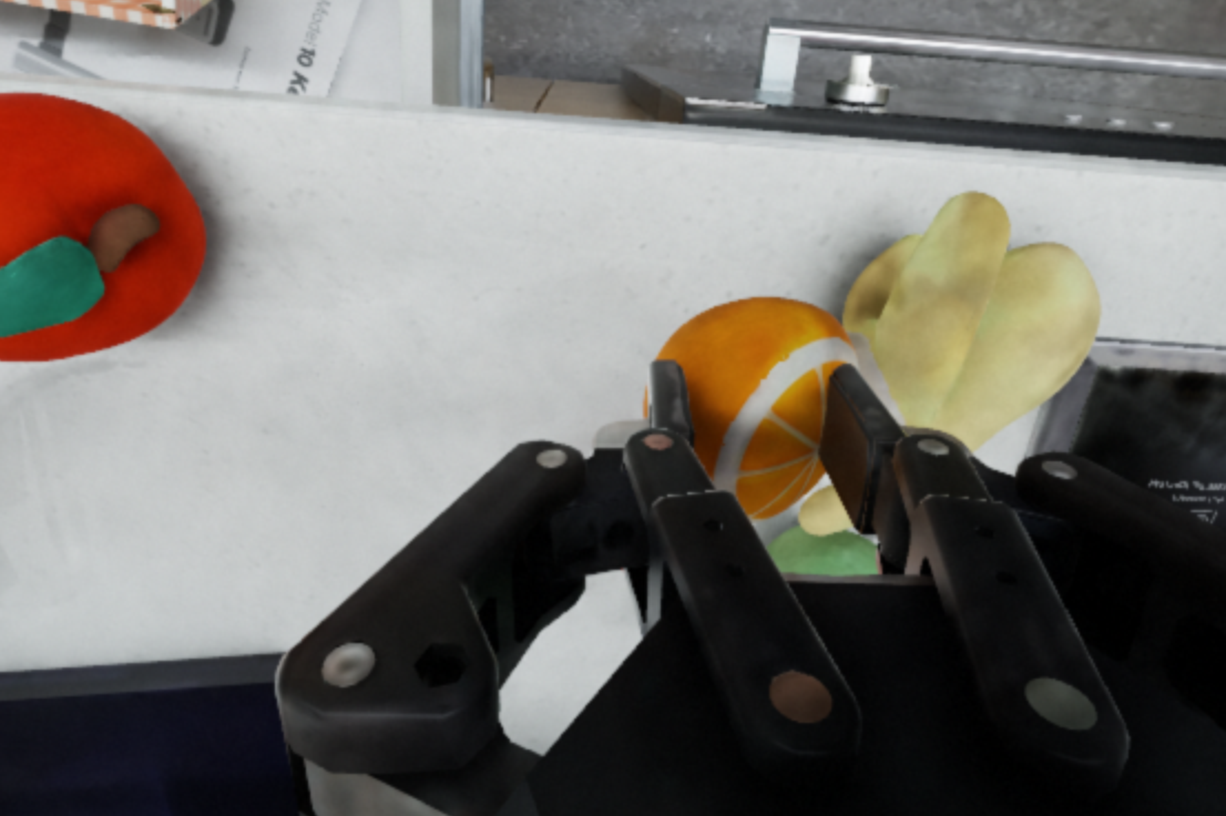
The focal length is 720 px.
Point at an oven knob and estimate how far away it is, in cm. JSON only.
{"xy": [859, 85], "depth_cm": 42.4}
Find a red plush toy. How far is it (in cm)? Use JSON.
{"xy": [14, 249], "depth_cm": 18.7}
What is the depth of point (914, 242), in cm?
25.4
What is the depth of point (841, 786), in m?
0.07
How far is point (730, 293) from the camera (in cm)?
27.2
